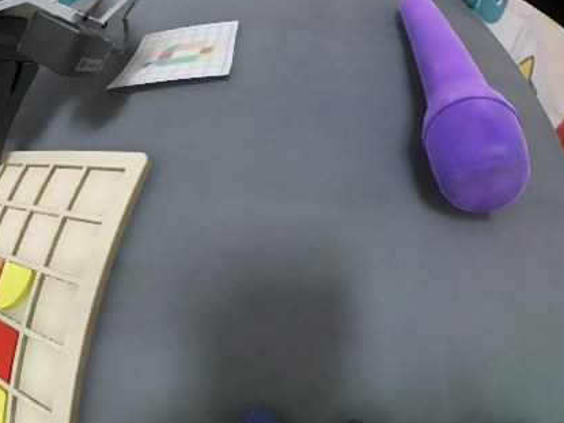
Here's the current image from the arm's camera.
Compute the norm of the vector from the pattern card at (205, 48) to the yellow quarter round tile at (10, 297). [cm]
Roughly 19.7 cm
Report the depth value at the wooden grid board at (68, 222). [cm]
Roughly 12.3 cm
Can you see whether the yellow quarter round tile at (10, 297) or the surface at (90, 57) is farther from the camera?
The surface at (90, 57)
Need to know if the pattern card at (205, 48) is further from the camera than the purple toy at (492, 161).
Yes
i need the depth for the surface at (480, 125)
[cm]
Roughly 9.3 cm
How far from the purple toy at (492, 161) is the wooden grid board at (68, 222), in cm?
Roughly 18.4 cm
Quick one: depth of the surface at (29, 272), in cm?
Roughly 10.5 cm
